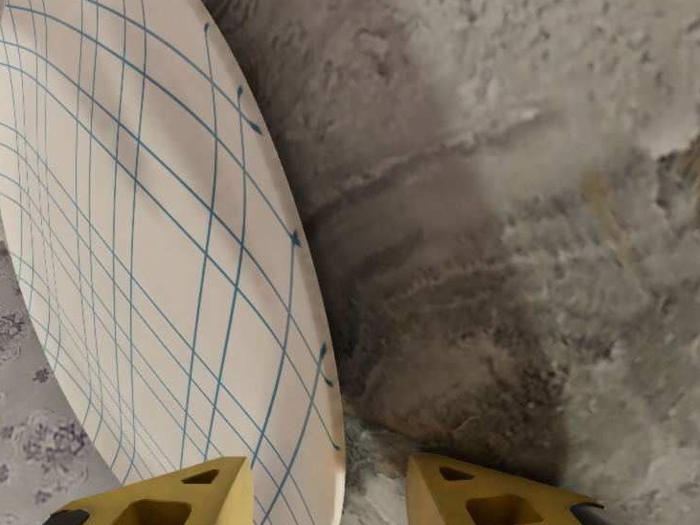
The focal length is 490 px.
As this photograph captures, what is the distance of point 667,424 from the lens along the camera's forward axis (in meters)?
0.057

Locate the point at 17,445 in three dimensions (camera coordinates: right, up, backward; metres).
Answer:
(-0.233, -0.125, -0.267)

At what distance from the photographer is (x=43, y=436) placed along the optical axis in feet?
0.923

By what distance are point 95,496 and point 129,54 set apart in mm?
102

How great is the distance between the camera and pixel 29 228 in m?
0.219

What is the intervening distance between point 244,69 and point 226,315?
0.056 meters

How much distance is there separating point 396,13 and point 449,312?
47mm

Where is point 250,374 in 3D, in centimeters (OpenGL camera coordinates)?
(-2.4, -2.7, -11.3)

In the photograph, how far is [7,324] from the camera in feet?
1.069

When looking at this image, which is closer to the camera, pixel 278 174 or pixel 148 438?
pixel 278 174

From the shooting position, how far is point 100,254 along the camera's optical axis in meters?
0.157

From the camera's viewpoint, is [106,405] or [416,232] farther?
[106,405]

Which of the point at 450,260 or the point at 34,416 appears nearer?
the point at 450,260

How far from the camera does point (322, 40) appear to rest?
0.250 ft

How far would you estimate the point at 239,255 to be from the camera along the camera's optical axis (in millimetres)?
100

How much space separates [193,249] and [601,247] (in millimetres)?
90

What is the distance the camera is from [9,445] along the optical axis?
0.264 m

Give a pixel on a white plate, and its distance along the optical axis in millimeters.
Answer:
(153,266), 131 millimeters
